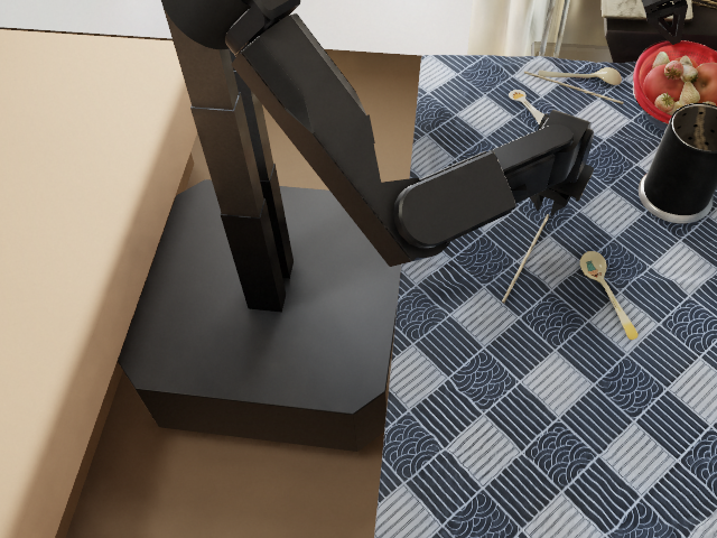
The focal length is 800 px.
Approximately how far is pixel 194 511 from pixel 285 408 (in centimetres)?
36.3

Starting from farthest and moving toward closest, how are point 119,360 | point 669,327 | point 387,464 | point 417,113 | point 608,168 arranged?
point 119,360
point 417,113
point 608,168
point 669,327
point 387,464

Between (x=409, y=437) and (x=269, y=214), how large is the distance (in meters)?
0.72

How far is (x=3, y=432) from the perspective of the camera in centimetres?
147.8

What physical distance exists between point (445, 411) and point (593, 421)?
209 millimetres

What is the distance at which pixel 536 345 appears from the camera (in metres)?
1.21

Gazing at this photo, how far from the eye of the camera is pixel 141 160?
6.083ft

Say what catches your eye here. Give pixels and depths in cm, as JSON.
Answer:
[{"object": "black utensil holder", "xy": [698, 173], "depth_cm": 123.4}, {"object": "cream spoon", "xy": [614, 80], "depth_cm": 150.8}, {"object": "large round fruit", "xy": [708, 76], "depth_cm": 138.0}]

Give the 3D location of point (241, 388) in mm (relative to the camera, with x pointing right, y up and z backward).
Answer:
(-255, -259, -1740)

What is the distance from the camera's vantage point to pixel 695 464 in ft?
3.58

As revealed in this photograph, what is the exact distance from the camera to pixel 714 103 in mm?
1385

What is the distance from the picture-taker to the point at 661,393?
1155 millimetres

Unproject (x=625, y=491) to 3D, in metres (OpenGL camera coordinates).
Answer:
(0.360, -0.300, -1.076)

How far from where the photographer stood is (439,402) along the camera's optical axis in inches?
45.72

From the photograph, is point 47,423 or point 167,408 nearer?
point 47,423

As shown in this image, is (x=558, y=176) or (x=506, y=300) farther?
(x=506, y=300)

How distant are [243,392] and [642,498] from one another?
91.6 centimetres

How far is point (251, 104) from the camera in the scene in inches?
56.66
